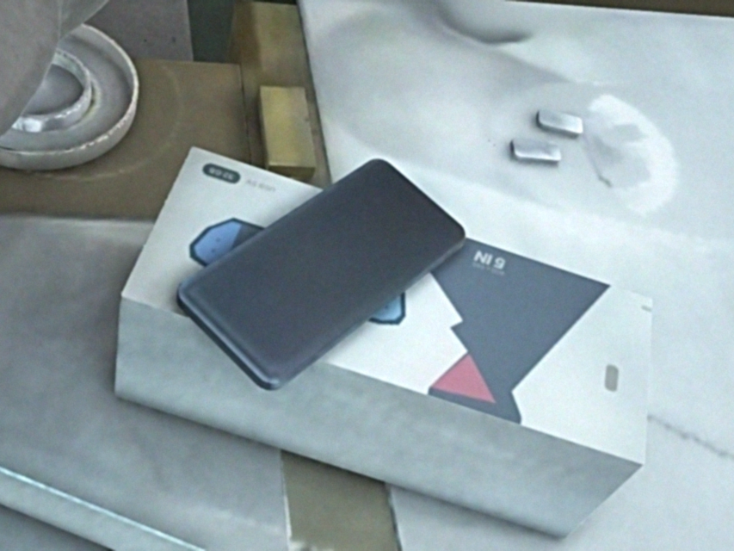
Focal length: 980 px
1. Which is the more faraway one, the spot at pixel [502, 78] or the dark blue-grey phone at [267, 328]?
the spot at pixel [502, 78]
2. What's farther from the viewpoint: the spot at pixel [478, 278] or the small grey rectangular block at [536, 148]?
the small grey rectangular block at [536, 148]
3. As seen in the photo, which lies farther from the camera: the spot at pixel [238, 293] or the yellow-tan rectangular block at [281, 118]?
the yellow-tan rectangular block at [281, 118]
4. How much is the distance from the small grey rectangular block at [536, 148] to the spot at pixel [209, 451]? A rough figure will do.
14 in
5. For this image, determine the depth of the spot at pixel [94, 114]. A rough figure will do.
26 in
6. Quick one: depth of the spot at pixel [599, 313]? A rough figure will do.
21 in
7. How far away from the viewer does the spot at pixel [137, 386] sit? A rough figure will do.
21 in
